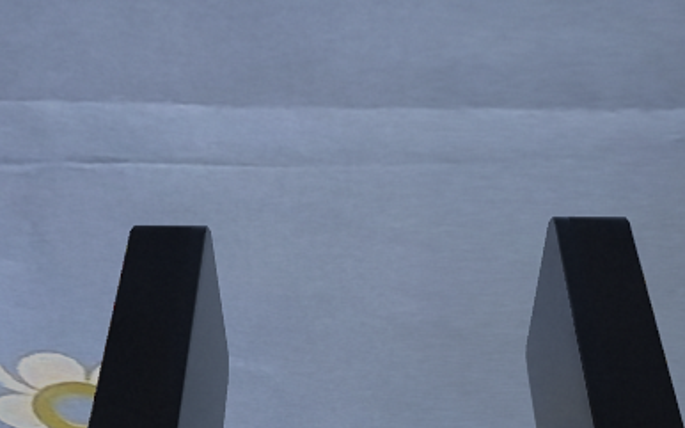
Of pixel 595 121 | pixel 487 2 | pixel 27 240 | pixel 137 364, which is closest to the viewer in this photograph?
pixel 137 364

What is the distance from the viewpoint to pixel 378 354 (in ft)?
0.890

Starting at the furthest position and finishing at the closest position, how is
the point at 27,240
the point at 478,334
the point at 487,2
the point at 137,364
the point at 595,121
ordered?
the point at 478,334, the point at 27,240, the point at 595,121, the point at 487,2, the point at 137,364

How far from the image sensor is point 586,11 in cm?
18.9

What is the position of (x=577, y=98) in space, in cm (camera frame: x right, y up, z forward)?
(4.6, 2.2, 20.7)

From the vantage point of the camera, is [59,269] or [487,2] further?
[59,269]

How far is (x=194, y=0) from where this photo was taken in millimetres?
189

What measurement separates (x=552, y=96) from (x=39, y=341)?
141mm

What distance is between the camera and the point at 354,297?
10.06 inches

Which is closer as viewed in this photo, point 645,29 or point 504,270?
point 645,29

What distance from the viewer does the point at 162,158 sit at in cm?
22.1

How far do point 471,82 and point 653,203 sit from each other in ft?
0.186

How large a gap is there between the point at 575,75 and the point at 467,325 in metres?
0.083

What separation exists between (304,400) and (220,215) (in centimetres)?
7.2

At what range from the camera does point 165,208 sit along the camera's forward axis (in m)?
0.232

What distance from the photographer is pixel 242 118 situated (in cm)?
21.2

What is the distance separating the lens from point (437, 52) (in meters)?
0.197

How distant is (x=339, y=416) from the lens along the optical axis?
290 millimetres

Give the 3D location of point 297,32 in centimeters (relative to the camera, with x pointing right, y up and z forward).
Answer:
(-0.8, 3.3, 19.4)

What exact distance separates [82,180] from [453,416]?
0.124 meters

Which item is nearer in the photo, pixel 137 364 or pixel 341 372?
pixel 137 364

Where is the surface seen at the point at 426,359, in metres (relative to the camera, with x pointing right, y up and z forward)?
(0.022, -0.037, 0.273)

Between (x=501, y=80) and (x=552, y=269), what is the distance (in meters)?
0.115
